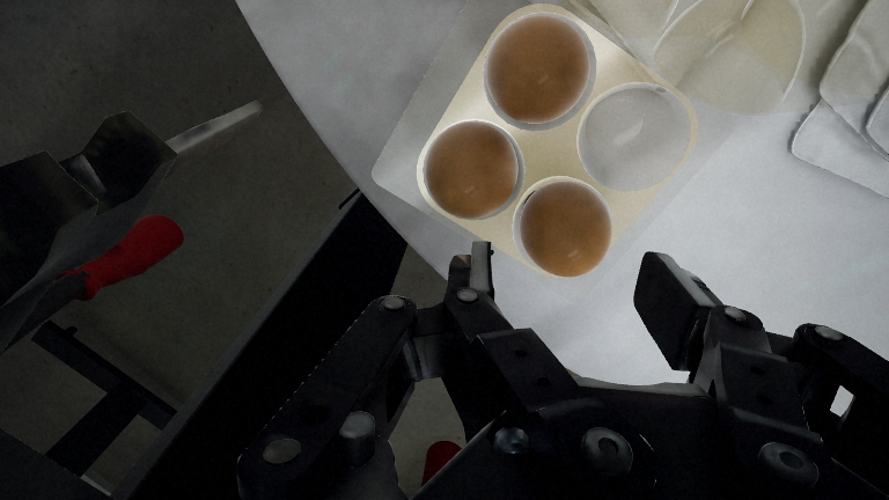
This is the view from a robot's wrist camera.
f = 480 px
Report fingertip-to-brown egg at x=564, y=219 range. Answer in millimeters. Number only.
39

the spot at pixel x=535, y=89 less than 100 millimetres from the end effector fingertips
True or false?
true

Does aligning the hand with the spot at pixel x=257, y=1 involve moving right? True or false?
false

State the up/down offset of the spot at pixel x=257, y=1 from the gripper's pointing line in the tool frame. Answer in millimeters.
up by 88

Which way is the spot at pixel x=872, y=229, left or right of the gripper jaws?
right

Robot, how far forward along the tool axis is the spot at pixel x=872, y=229 from your fingertips (millimeters)? Number only.
88

Work out how far the spot at pixel x=257, y=1 is from the camera's viewpoint. Answer in millimeters. Number only.
225

